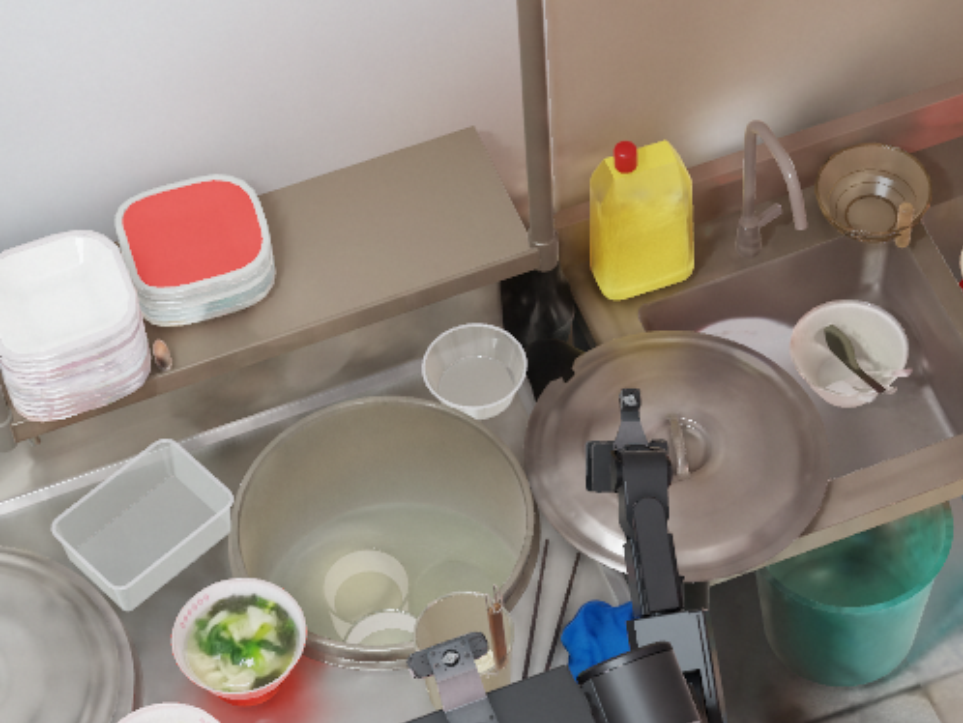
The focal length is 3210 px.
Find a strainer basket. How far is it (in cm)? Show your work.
Pixel: (855, 202)
Opposite edges: (816, 178), (930, 206)
Apparent size = sqrt((930 - 816)^2 + (206 - 178)^2) = 117 px
True size: about 17.4 cm
Distance from the camera = focal length * true size / apparent size = 3210 * 17.4 / 117 = 477.4 cm
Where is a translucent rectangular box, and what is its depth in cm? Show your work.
Pixel: (159, 522)
Opposite edges: (83, 572), (210, 472)
Apparent size = sqrt((210 - 83)^2 + (572 - 472)^2) = 162 px
True size: about 22.1 cm
Distance from the camera = focal length * true size / apparent size = 3210 * 22.1 / 162 = 437.9 cm
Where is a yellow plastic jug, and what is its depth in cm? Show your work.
Pixel: (621, 196)
Opposite edges: (590, 220), (691, 220)
Apparent size = 691 - 590 = 101 px
True size: about 14.5 cm
Distance from the camera = focal length * true size / apparent size = 3210 * 14.5 / 101 = 460.8 cm
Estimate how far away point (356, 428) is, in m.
4.585
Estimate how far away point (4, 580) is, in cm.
435.6
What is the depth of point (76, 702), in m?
4.246
